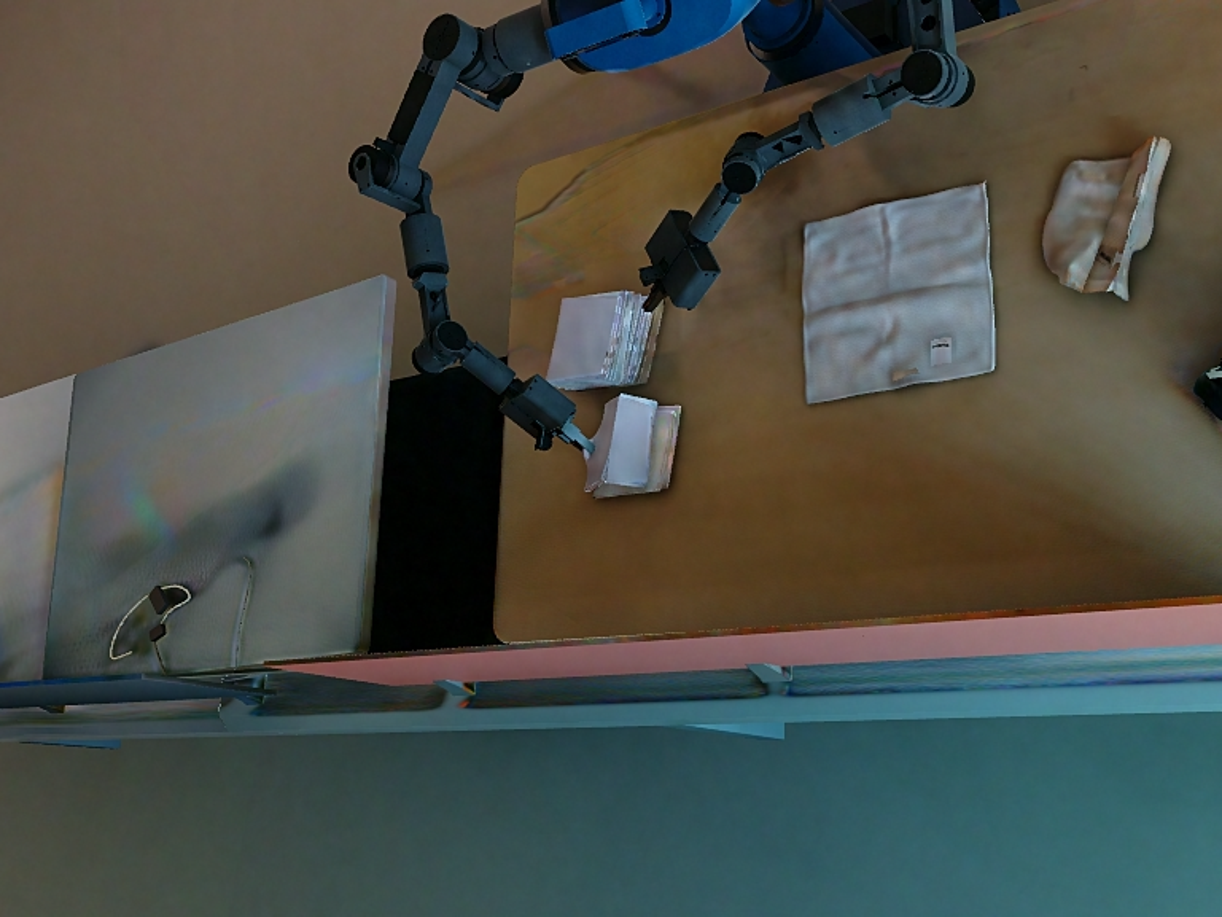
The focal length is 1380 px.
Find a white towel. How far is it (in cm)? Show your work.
Position in the image: (877, 277)
Edges: (803, 309), (991, 276)
Apparent size = √((991 − 803)² + (309 − 276)²) = 191 px
Real size ≈ 30.4 cm
Distance = focal length × real size / apparent size = 1380 × 30.4 / 191 = 219.6 cm
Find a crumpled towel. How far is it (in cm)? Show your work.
Position in the image: (1113, 222)
Edges: (1077, 291), (1121, 157)
Apparent size = √((1121 − 1077)² + (291 − 157)²) = 141 px
Real size ≈ 20.8 cm
Distance = focal length × real size / apparent size = 1380 × 20.8 / 141 = 203.6 cm
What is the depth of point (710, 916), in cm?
287.9
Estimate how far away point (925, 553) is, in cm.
200.4
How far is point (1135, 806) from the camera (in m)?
2.46
